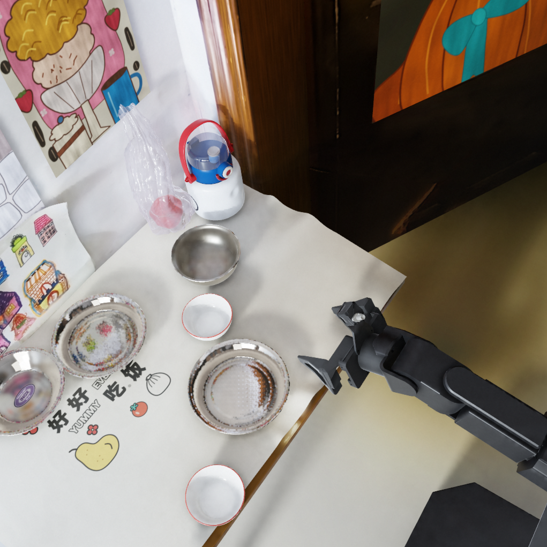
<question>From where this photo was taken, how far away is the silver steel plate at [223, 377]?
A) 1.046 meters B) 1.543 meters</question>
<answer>A</answer>
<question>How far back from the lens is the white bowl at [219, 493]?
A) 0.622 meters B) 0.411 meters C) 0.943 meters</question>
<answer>C</answer>
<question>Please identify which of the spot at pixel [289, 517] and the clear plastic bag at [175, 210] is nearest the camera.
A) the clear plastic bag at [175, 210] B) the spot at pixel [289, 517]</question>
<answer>A</answer>
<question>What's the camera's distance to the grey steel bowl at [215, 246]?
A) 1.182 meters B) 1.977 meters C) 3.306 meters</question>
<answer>A</answer>
